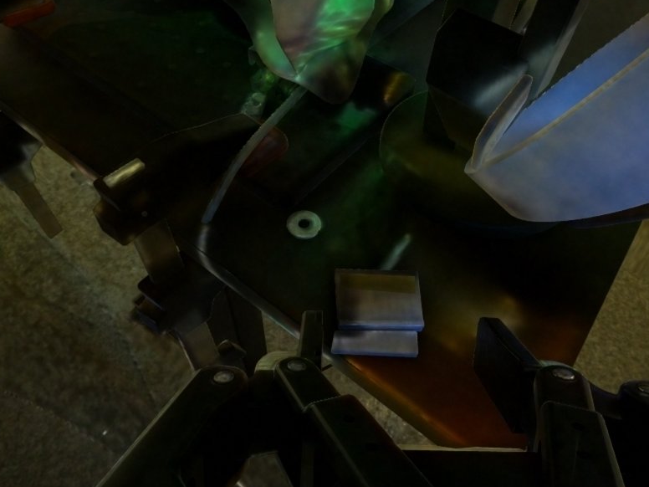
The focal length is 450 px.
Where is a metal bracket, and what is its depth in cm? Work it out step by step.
Position in the image: (378, 323)
Endpoints: (337, 310), (422, 314)
Apparent span = sqrt((422 - 337)**2 + (314 - 310)**2) = 85 px
Physical span ~ 4.0 cm
Depth = focal length * physical span / apparent span = 450 * 4.0 / 85 = 21.2 cm
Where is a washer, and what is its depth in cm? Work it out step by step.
Position in the image: (311, 229)
Endpoints: (287, 224), (320, 224)
Apparent span = 320 - 287 = 33 px
Physical span ~ 1.8 cm
Depth = focal length * physical span / apparent span = 450 * 1.8 / 33 = 24.5 cm
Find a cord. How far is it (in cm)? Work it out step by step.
Position in the image: (220, 192)
Endpoints: (203, 215), (298, 87)
Apparent span = sqrt((298 - 203)**2 + (215 - 87)**2) = 159 px
Physical span ~ 8.8 cm
Depth = focal length * physical span / apparent span = 450 * 8.8 / 159 = 24.9 cm
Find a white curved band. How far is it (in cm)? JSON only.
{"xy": [615, 166], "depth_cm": 11.7}
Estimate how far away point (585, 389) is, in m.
0.112
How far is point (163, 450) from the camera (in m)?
0.086
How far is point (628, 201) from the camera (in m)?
0.120
